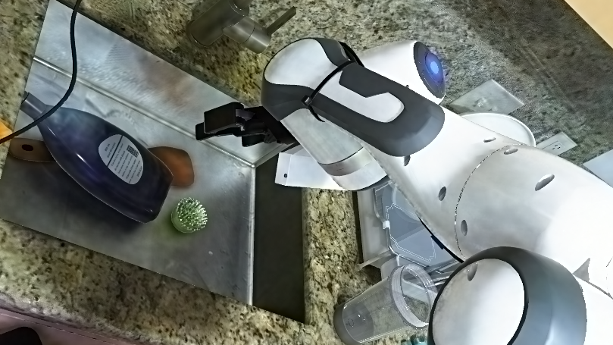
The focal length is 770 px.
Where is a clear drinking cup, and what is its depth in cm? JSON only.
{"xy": [357, 325], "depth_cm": 123.7}
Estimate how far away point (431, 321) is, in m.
0.482
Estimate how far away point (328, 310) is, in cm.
127.7
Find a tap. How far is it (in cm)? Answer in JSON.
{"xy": [205, 37], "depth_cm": 132.3}
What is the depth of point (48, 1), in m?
1.124
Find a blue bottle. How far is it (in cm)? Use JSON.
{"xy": [114, 180], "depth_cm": 119.4}
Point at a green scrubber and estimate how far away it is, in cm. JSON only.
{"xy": [189, 223], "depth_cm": 130.4}
